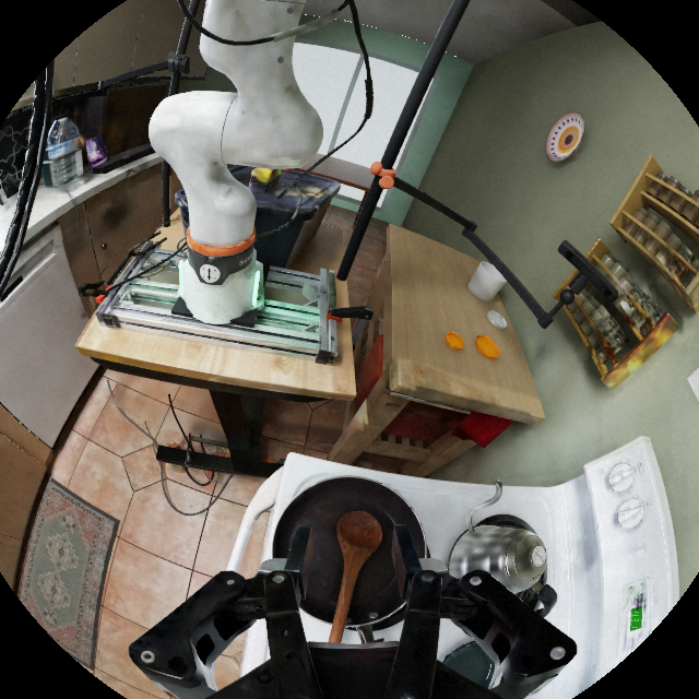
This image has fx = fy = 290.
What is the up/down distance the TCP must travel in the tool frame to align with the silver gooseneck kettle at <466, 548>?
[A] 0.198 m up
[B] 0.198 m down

B

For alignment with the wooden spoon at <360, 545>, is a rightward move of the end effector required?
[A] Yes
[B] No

A

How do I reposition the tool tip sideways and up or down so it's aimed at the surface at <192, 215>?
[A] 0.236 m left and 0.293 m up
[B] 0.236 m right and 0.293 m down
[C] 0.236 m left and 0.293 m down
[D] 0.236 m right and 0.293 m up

A

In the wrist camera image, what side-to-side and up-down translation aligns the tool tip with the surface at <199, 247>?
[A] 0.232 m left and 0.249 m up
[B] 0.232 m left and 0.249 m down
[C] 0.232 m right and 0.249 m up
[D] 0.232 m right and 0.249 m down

A

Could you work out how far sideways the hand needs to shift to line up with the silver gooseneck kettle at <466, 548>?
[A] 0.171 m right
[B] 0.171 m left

A

